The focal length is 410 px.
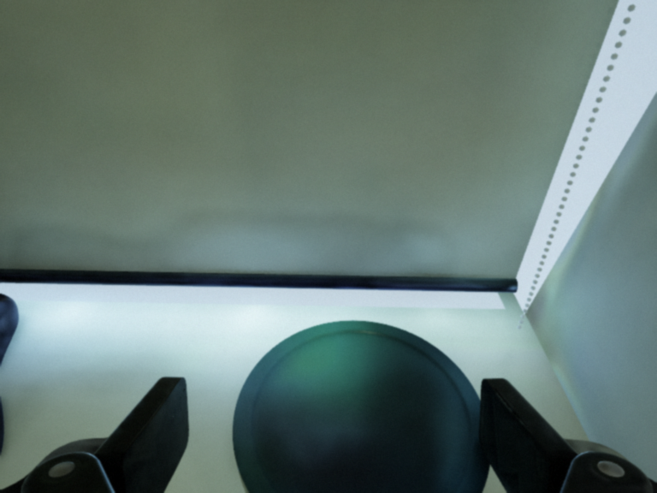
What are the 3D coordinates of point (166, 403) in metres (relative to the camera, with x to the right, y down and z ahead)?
(-0.041, 0.040, 0.104)

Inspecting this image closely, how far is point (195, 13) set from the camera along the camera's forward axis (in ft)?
0.995

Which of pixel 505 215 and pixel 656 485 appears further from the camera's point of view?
pixel 505 215

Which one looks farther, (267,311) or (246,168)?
(267,311)

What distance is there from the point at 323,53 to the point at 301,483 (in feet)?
0.975

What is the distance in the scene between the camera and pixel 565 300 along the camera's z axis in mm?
386

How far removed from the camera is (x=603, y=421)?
32.6 centimetres

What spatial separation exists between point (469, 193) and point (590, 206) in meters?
0.100

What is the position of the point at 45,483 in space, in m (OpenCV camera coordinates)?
(-0.049, 0.041, 0.070)

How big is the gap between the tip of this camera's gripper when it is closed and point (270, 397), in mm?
21

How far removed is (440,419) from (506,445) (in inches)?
1.10

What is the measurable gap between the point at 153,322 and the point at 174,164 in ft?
0.607

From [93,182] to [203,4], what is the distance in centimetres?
19.5

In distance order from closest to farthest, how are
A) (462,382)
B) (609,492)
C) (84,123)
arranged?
(609,492) < (462,382) < (84,123)

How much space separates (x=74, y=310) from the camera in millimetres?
467

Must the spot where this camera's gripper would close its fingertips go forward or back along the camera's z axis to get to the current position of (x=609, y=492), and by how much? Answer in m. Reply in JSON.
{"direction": "back", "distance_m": 0.065}

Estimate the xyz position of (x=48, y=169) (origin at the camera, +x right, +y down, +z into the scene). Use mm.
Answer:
(-260, -72, 379)

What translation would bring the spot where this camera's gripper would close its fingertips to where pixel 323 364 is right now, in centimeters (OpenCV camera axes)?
(-0.3, -0.5, 1.2)

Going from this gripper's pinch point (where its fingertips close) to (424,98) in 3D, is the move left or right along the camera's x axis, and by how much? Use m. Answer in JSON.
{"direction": "right", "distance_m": 0.077}

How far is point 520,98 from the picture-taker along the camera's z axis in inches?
13.14

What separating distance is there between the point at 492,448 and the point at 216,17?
324 millimetres

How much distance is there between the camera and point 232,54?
31.9 centimetres

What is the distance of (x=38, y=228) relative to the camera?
1.368 ft

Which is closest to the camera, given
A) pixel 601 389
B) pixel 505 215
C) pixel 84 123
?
pixel 601 389

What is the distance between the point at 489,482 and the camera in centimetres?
31.5

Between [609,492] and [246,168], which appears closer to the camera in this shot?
[609,492]

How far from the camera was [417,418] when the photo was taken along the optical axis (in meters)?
0.128
